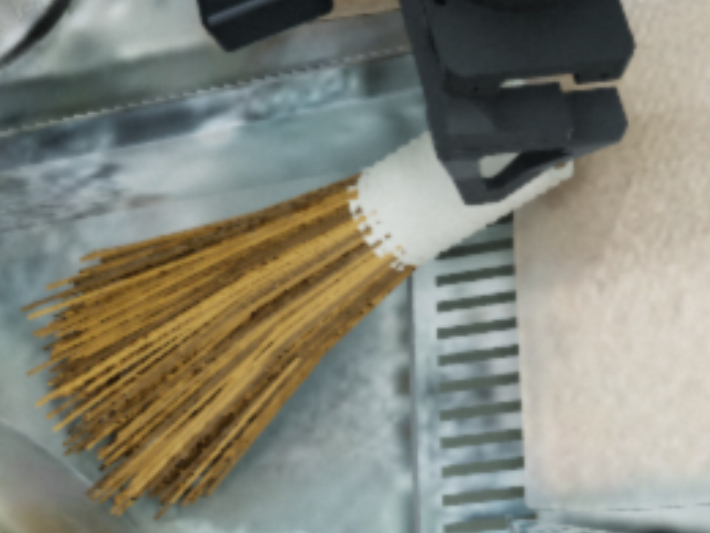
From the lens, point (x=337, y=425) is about 35.4 inches away.
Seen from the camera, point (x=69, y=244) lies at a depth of 38.7 inches.
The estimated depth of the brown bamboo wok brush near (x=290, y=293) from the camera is 33.3 inches.
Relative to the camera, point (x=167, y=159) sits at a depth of 36.6 inches.
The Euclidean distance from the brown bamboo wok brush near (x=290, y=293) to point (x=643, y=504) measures 6.6 inches.
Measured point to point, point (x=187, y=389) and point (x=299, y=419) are 2.2 inches apart.
